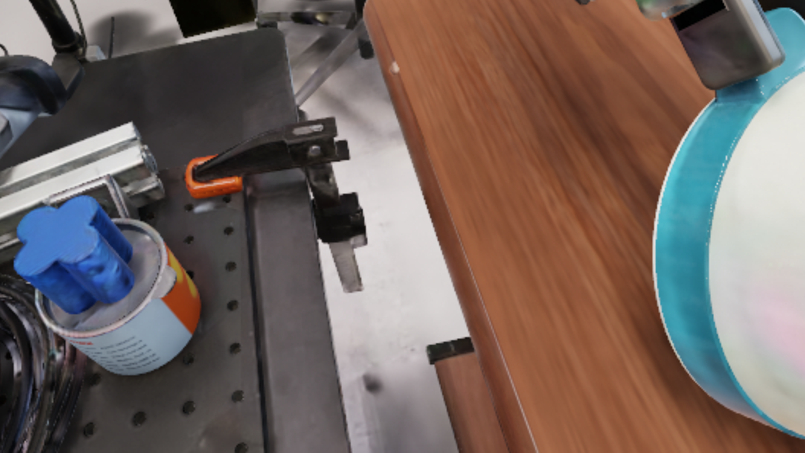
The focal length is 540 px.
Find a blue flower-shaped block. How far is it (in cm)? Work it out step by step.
Pixel: (55, 250)
Endpoints: (35, 209), (110, 303)
Span in the image = √((110 - 35)² + (303 - 209)²) = 120 px
Physical span ≈ 5.5 cm
Distance = focal length · physical span / span in the image = 540 · 5.5 / 120 = 24.8 cm
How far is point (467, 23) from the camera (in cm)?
38.7
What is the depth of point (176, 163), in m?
0.396
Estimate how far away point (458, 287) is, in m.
0.272
